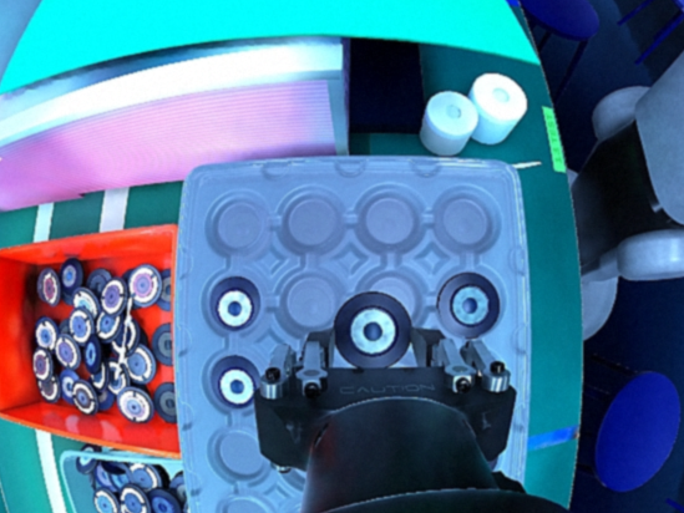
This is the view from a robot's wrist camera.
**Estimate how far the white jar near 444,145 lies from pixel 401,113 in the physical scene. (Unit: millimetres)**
Close to 62 mm.

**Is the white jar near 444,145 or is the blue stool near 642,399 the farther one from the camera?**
The blue stool is further.

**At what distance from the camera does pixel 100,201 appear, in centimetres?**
Maybe 42.3 cm.

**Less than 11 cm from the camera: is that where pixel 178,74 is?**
Nope.

